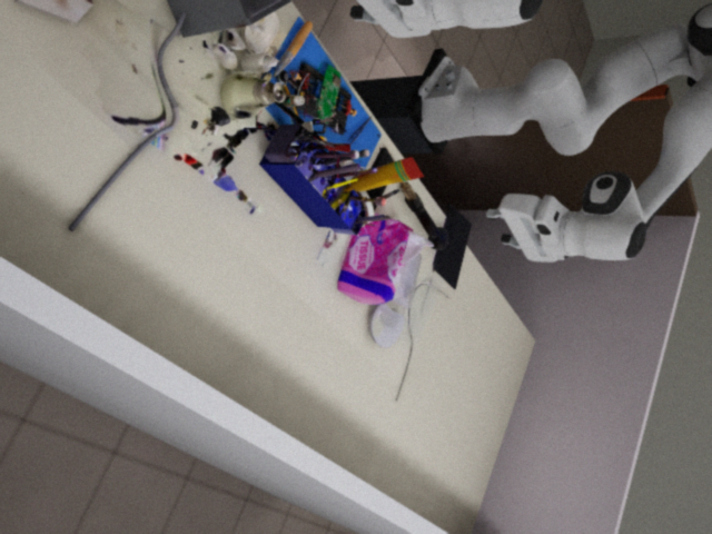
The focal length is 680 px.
- Which lies at the greater depth: the pink tissue pack @ x=377, y=243 or the glass pump bottle @ x=230, y=94?
- the pink tissue pack
- I'm trying to tell which is farther from the camera, point x=505, y=389 or the green circuit board @ x=330, y=87.
- point x=505, y=389
- Can you tell me whether point x=377, y=426 or point x=457, y=148 is closer to the camera?
- point x=377, y=426
- For point x=102, y=248 and point x=610, y=122, which is farther from the camera?
- point x=610, y=122
- From the camera's point of view, which is nearer: point x=238, y=131 or point x=624, y=484?
- point x=238, y=131
- Tell me the distance between point x=457, y=148 and point x=624, y=484. (Unit: cm) No need to be exact. Say it as you would aloud.
- one hundred twenty-nine centimetres
- Work out how far the green circuit board @ x=330, y=87 is from the glass pump bottle @ x=230, y=94. (Unit: cm) No need to be exact. Say it as you would aloud.
- twenty-nine centimetres
